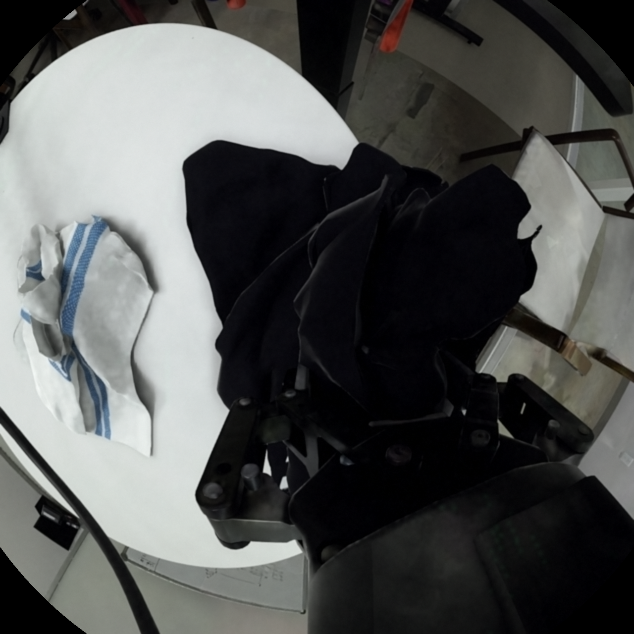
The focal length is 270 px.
I'd like the distance from the camera to point [369, 467].
A) 3.2 cm
B) 6.4 cm
C) 1.6 cm
D) 12.6 cm
Answer: B
What's the camera depth reading for the white towel @ [72, 371]?
A) 10.2 cm
B) 6.0 cm
C) 17.4 cm
D) 29.6 cm
Answer: C
For point [617, 368] and point [117, 542], which is farther from the camera?
A) point [617, 368]
B) point [117, 542]
Answer: B
Please verify whether the lens is less than 30 cm from point [57, 313].
A) No
B) Yes
Answer: B
How far from the camera would you say point [446, 87] is?
A) 70.5 cm
B) 44.9 cm
Answer: A
